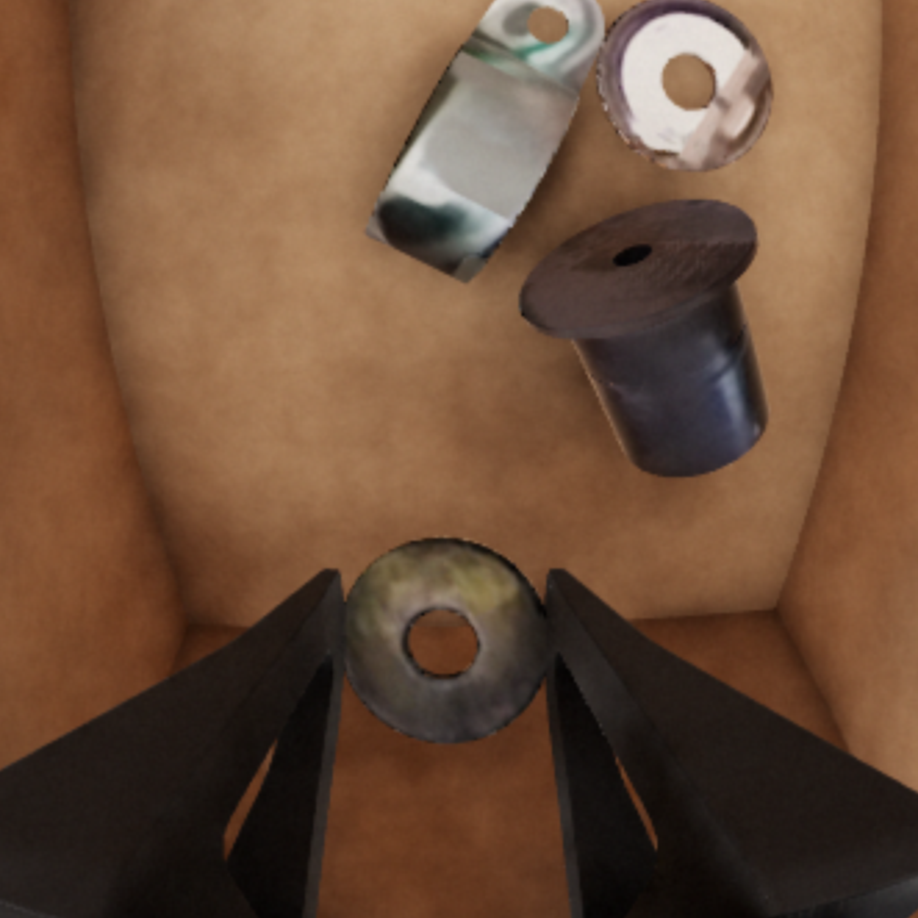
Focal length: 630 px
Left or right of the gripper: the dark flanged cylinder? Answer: right
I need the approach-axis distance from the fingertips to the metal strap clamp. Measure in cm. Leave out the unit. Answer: 4.3
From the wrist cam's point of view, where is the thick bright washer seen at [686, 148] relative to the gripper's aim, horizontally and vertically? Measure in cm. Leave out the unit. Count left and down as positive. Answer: (-5.1, -7.6)
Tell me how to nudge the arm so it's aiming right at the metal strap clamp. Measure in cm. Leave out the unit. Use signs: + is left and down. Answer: (-1.2, -8.8)
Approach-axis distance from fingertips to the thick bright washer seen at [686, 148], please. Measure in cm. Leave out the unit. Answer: 5.2
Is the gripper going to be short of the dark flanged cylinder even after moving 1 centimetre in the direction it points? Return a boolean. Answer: true
